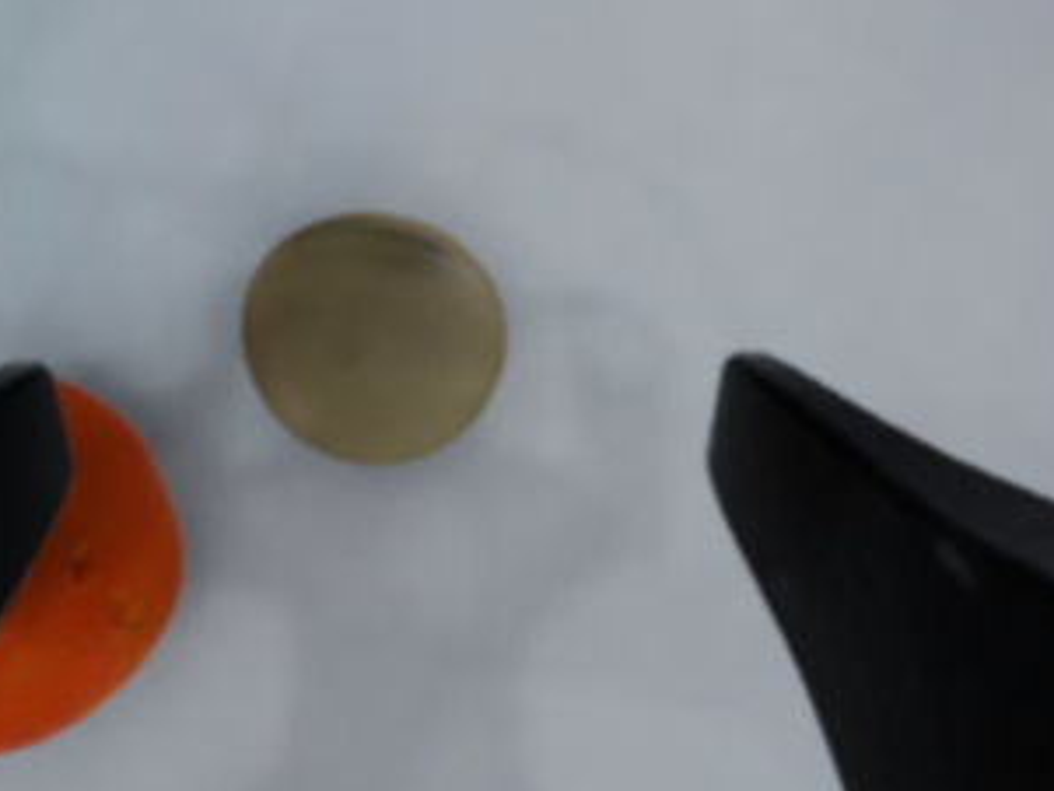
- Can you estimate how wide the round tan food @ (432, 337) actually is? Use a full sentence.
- The round tan food @ (432, 337) has a width of 6.8 centimeters.
